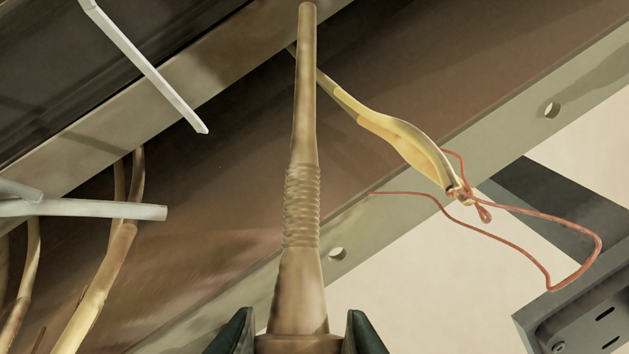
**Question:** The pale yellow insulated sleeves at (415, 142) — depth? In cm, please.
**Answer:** about 16.7 centimetres

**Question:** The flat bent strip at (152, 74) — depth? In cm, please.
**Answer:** about 23.2 centimetres

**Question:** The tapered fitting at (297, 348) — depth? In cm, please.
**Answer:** about 8.1 centimetres

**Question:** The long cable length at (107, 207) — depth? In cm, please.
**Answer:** about 23.0 centimetres

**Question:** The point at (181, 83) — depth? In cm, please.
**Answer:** about 28.4 centimetres

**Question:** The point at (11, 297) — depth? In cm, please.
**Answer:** about 38.0 centimetres

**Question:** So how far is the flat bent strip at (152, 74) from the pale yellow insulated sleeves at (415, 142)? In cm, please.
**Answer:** about 16.9 centimetres

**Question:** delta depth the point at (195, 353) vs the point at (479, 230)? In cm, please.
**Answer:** about 8.2 centimetres

